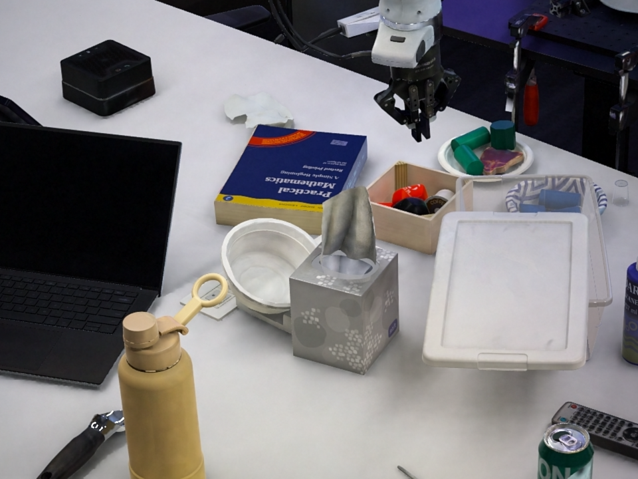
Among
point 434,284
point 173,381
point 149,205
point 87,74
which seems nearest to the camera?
point 173,381

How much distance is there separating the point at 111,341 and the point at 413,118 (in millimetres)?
550

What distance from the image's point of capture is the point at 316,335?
240.2 cm

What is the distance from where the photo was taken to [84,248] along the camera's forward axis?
260.9cm

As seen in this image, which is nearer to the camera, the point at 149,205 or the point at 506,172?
the point at 149,205

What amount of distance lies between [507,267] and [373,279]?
18.1 centimetres

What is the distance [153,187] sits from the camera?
2589 millimetres

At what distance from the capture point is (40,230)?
262.9cm

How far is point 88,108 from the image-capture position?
3.057 meters

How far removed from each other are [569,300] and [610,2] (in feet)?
2.485

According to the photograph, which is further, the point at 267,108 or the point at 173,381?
the point at 267,108

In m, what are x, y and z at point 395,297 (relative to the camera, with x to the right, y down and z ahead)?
(0.105, 0.080, 2.440)

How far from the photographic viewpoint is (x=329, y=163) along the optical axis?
2.794 m

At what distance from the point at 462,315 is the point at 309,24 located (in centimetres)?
126.6

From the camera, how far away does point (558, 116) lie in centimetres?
451.9

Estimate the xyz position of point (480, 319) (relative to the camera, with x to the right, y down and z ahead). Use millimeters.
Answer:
(207, 103, 2295)

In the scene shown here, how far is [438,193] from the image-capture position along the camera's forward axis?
2.710 metres

